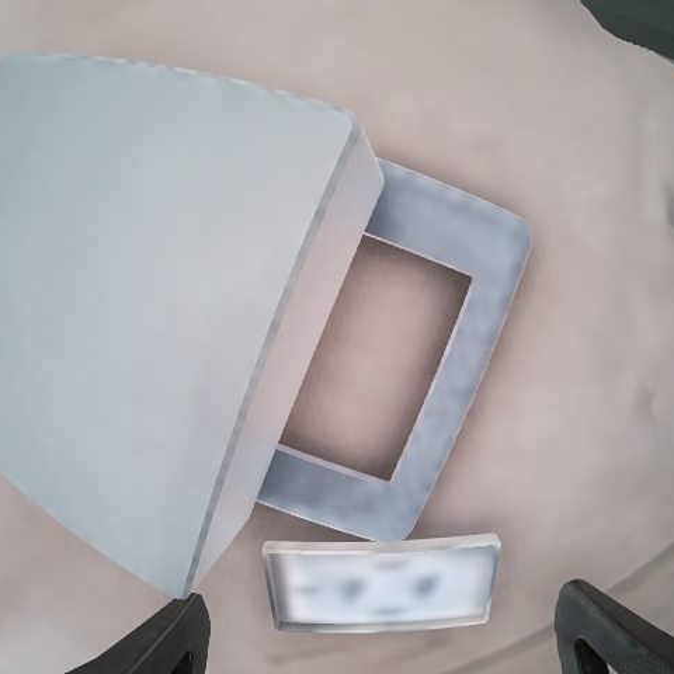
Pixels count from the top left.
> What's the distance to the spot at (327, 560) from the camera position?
About 102 mm from the camera.
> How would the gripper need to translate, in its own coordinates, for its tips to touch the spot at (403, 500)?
The move is 4 mm right, 26 mm up and 15 mm forward.
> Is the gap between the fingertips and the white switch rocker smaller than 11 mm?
no
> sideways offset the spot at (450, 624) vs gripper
Should be 20 mm right.
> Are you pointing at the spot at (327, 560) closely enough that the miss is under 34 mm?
yes
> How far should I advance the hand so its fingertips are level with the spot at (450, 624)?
It's 11 mm.
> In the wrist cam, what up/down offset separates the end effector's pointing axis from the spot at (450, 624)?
21 mm down.
